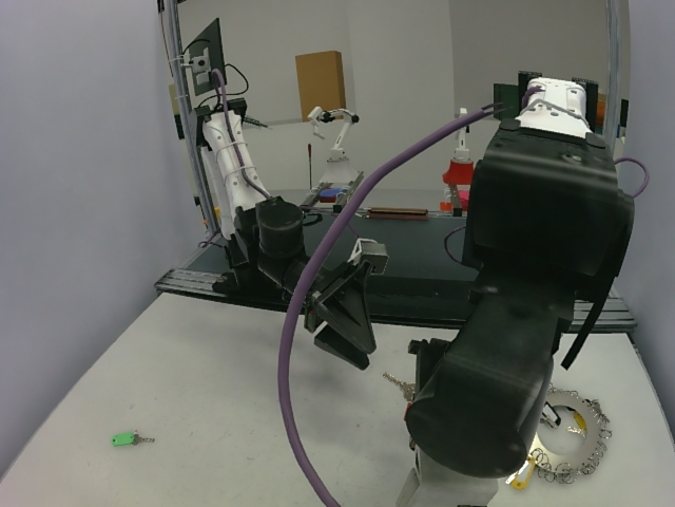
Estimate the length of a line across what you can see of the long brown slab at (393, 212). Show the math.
Physical size ≈ 20.3 cm
Edges: (366, 212), (428, 214)
Apparent size = sqrt((428 - 366)^2 + (214 - 212)^2) = 62 px
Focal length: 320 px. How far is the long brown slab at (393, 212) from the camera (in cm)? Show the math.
Depth = focal length * physical size / apparent size = 320 * 20.3 / 62 = 104.8 cm
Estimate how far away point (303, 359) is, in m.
0.528
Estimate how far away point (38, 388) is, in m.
0.406
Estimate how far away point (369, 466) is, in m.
0.347
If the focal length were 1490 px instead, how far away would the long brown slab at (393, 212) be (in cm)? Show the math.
Depth = focal length * physical size / apparent size = 1490 * 20.3 / 62 = 487.9 cm
